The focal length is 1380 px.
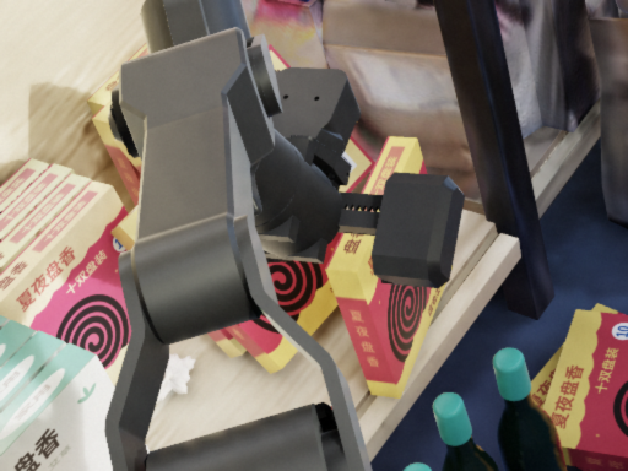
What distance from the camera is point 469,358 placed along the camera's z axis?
1.14 m

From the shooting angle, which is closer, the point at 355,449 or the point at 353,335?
the point at 355,449

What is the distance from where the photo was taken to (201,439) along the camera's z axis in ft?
1.54

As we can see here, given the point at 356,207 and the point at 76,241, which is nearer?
the point at 356,207

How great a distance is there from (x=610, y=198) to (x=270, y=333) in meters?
0.35

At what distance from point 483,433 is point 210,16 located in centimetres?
48.0

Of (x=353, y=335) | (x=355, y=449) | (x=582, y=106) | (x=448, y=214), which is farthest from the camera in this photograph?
(x=582, y=106)

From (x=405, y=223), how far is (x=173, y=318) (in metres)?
0.31

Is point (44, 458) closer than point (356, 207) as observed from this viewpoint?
No

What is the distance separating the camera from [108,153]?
1153mm

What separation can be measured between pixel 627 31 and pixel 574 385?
0.27m

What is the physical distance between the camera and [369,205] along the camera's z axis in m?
0.80

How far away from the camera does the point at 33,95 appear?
1.07 meters

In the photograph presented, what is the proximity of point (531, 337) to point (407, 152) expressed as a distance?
250 mm

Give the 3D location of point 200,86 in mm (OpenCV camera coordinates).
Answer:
(-51, -67, 620)

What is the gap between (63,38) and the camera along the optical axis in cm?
107.9

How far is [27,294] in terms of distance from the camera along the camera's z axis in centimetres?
98.3

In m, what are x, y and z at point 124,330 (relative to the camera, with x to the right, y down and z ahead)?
(-0.146, 0.073, 1.066)

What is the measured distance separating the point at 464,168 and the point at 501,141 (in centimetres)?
12.2

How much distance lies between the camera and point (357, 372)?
1.02 m

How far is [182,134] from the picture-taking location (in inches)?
23.05

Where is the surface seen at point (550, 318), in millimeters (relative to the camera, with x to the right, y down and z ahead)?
(197, 69, 1149)

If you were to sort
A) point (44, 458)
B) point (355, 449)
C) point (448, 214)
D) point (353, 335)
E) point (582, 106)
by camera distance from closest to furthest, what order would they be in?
1. point (355, 449)
2. point (448, 214)
3. point (44, 458)
4. point (353, 335)
5. point (582, 106)
